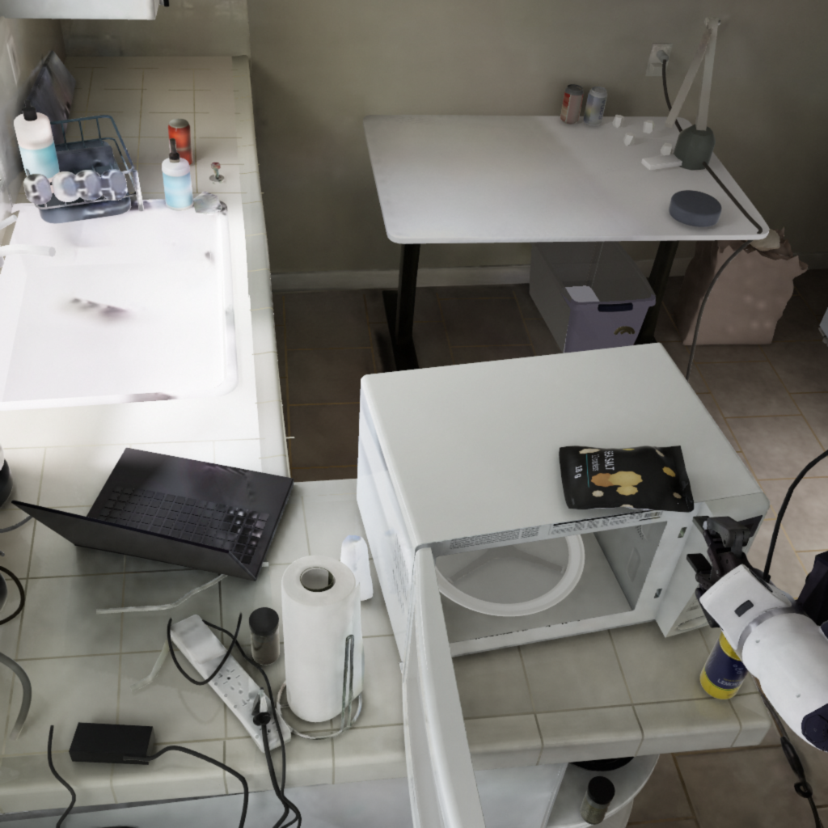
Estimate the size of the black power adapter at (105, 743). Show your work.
Actual span ≈ 11.0 cm
Edges: (72, 741), (152, 746)
Span in pixels = √((152 − 72)² + (746 − 741)²) = 80 px
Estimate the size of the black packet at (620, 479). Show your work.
Actual span ≈ 18.0 cm
Edges: (561, 479), (688, 479)
Span in pixels = 688 − 561 = 127 px
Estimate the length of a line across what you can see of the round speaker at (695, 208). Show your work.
Actual span ≈ 15.5 cm
Edges: (669, 203), (720, 213)
Span in pixels = √((720 − 669)² + (213 − 203)²) = 52 px
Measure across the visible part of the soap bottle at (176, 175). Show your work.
Actual span ≈ 17.9 cm
Edges: (172, 138), (180, 210)
Span in pixels = √((180 − 172)² + (210 − 138)²) = 72 px
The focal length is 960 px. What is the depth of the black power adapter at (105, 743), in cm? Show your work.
Distance = focal length × actual span / span in pixels = 960 × 11.0 / 80 = 132.0 cm
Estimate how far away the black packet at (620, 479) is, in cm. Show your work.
Distance = focal length × actual span / span in pixels = 960 × 18.0 / 127 = 136.1 cm
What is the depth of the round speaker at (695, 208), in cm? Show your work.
Distance = focal length × actual span / span in pixels = 960 × 15.5 / 52 = 286.2 cm
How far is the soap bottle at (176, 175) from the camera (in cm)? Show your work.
Distance = focal length × actual span / span in pixels = 960 × 17.9 / 72 = 238.7 cm
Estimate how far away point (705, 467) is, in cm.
141.6
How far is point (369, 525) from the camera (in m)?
1.615
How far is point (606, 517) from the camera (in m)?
1.342
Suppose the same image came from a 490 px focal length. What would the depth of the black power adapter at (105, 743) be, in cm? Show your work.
Distance = focal length × actual span / span in pixels = 490 × 11.0 / 80 = 67.4 cm
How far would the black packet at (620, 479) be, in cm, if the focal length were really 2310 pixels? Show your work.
Distance = focal length × actual span / span in pixels = 2310 × 18.0 / 127 = 327.4 cm
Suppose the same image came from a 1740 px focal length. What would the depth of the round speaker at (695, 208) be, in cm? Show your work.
Distance = focal length × actual span / span in pixels = 1740 × 15.5 / 52 = 518.7 cm
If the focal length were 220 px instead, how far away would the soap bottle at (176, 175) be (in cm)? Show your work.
Distance = focal length × actual span / span in pixels = 220 × 17.9 / 72 = 54.7 cm
